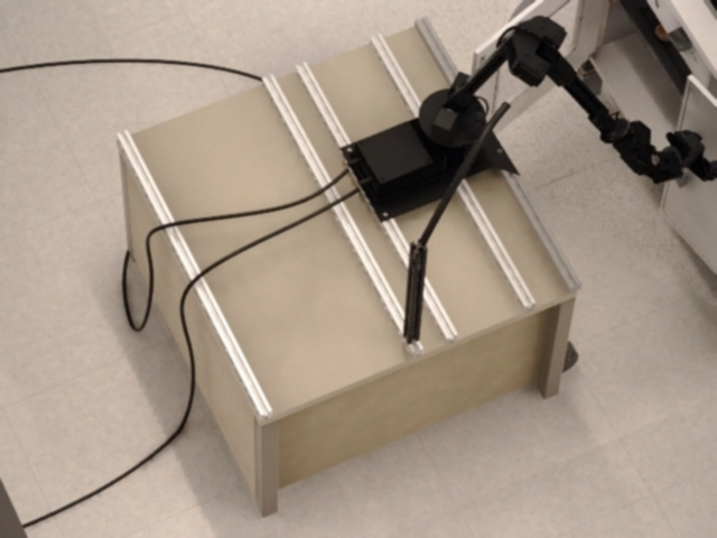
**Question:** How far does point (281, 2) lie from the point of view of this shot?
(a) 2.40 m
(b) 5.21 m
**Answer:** b

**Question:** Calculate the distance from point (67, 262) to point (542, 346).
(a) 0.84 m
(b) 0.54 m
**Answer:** a

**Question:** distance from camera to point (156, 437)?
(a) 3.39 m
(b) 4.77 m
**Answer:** b

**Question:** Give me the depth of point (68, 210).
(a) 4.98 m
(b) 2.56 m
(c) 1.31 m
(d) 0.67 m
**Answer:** a

